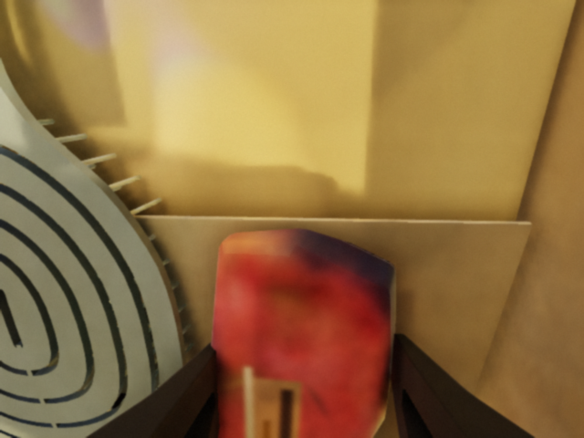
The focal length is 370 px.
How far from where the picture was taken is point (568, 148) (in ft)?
0.304

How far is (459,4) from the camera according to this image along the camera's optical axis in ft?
0.294

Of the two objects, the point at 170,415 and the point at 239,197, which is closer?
the point at 170,415

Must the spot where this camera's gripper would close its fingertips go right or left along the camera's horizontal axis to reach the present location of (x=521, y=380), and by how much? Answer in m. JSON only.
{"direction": "right", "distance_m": 0.065}

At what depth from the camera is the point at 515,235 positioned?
0.330 feet

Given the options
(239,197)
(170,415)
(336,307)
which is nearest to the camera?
(170,415)

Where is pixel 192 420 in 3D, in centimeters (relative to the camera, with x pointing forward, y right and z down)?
(8.3, -2.3, 4.5)

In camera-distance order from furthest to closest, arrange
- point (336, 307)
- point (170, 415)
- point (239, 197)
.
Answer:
point (239, 197)
point (336, 307)
point (170, 415)

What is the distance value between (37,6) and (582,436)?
171 mm

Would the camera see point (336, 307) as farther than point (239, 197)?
No

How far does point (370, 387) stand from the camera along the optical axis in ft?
0.324

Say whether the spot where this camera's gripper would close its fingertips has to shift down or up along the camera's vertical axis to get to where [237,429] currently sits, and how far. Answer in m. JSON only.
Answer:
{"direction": "down", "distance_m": 0.019}

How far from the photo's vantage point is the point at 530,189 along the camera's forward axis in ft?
0.355

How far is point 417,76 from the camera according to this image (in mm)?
97

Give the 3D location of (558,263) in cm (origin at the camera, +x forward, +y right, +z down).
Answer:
(9.6, 6.9, 1.1)

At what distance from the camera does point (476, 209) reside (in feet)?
0.365

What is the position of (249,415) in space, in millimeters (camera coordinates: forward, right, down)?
(103, -12, 55)

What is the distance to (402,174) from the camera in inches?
4.25

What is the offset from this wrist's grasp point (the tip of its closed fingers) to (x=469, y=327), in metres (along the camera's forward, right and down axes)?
(0.005, 0.051, -0.006)

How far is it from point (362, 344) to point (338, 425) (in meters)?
0.028

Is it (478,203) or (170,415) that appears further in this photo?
(478,203)

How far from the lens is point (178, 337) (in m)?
0.108

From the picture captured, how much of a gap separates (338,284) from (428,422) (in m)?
0.035

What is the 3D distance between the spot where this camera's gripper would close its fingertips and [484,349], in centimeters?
5.9

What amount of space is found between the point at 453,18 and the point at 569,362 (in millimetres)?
90

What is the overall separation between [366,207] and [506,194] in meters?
0.041

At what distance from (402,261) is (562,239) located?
40mm
